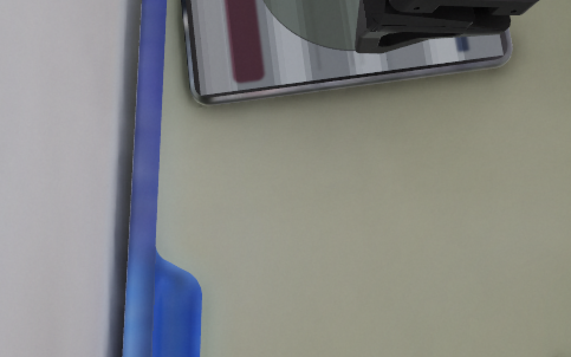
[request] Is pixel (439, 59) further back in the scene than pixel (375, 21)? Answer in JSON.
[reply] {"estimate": true}
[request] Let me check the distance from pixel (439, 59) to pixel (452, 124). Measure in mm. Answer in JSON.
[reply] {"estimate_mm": 33}
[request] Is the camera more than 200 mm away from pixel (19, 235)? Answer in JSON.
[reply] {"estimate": true}
